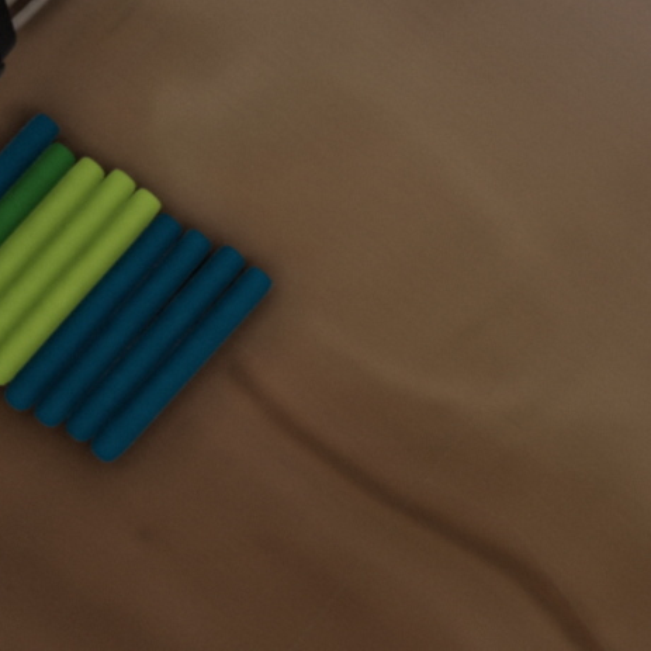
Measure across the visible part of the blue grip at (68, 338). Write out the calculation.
Real span ≈ 10.2 cm
Opposite edges: (11, 405), (174, 219)
Span in pixels = √((174 - 11)² + (405 - 219)²) = 247 px
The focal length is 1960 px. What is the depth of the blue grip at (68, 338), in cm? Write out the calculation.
Distance = focal length × real span / span in pixels = 1960 × 10.2 / 247 = 80.9 cm
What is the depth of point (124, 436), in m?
0.790
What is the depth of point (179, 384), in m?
0.798
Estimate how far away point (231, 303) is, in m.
0.805
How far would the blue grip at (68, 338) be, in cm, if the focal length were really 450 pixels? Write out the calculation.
Distance = focal length × real span / span in pixels = 450 × 10.2 / 247 = 18.6 cm
